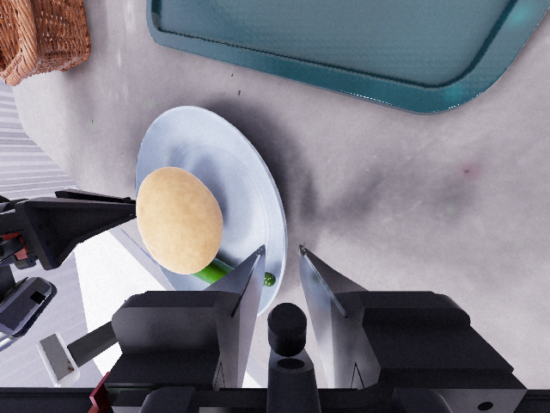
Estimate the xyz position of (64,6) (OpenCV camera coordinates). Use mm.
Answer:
(-245, -233, 234)

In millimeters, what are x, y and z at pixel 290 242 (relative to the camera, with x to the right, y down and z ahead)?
(12, 29, 165)

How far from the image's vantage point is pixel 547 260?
0.300 feet

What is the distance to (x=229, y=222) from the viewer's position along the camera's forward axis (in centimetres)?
19.1

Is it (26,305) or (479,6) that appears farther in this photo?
(26,305)

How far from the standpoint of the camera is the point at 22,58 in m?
0.213

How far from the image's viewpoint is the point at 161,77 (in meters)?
0.205

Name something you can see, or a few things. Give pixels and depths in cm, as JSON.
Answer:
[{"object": "yellowish-brown oval produce", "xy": [164, 204], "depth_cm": 14.4}]

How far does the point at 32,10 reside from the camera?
0.206m

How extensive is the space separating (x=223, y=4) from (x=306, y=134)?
11.5 centimetres

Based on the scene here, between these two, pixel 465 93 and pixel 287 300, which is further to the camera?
pixel 287 300

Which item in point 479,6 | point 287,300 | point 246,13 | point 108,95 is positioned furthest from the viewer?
point 108,95

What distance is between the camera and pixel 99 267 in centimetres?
46.0

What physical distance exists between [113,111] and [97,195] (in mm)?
129

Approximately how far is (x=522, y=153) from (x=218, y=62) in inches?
7.68

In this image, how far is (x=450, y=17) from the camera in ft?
0.293

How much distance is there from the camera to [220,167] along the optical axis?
0.594 ft

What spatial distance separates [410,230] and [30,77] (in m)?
0.737
